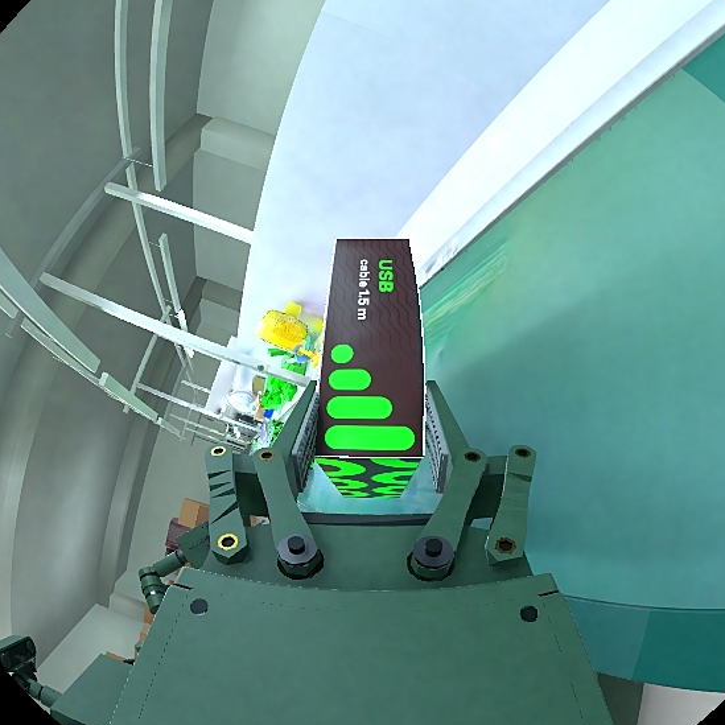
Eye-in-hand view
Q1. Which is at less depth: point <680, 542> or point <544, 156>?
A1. point <680, 542>

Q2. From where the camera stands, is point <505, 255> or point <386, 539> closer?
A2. point <386, 539>

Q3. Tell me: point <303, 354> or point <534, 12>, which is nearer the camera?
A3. point <534, 12>

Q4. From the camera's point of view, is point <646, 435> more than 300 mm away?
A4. nope

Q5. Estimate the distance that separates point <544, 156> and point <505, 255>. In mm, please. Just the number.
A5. 139

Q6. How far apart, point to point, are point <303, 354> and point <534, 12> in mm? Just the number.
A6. 1209

